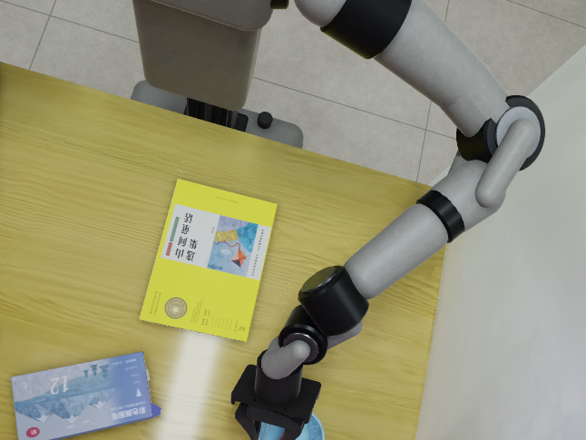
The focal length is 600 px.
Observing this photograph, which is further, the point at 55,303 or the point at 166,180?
the point at 166,180

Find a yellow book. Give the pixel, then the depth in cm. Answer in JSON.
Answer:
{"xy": [211, 226], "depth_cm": 101.3}

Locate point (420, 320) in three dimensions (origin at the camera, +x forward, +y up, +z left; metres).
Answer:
(1.035, -0.177, -0.224)

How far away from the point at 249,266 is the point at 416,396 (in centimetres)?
35.9

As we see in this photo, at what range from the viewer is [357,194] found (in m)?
1.081

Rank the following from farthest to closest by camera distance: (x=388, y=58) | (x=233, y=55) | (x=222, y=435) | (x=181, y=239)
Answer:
(x=181, y=239) → (x=222, y=435) → (x=233, y=55) → (x=388, y=58)

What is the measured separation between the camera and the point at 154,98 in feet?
5.393

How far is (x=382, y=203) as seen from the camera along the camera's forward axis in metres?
1.084

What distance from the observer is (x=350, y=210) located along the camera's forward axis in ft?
3.512

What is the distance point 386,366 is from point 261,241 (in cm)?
30.1

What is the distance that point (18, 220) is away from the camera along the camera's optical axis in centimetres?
98.0

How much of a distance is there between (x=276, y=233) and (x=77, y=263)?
1.047 feet

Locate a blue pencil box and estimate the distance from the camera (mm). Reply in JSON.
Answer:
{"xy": [122, 378], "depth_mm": 922}

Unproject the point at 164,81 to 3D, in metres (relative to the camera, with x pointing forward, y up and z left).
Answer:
(0.995, 0.220, 0.203)

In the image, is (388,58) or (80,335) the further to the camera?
(80,335)

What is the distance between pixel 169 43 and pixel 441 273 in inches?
23.19

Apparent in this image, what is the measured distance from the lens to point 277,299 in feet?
3.303

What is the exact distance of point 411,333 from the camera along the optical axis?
3.367ft

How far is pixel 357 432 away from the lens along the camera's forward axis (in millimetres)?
966
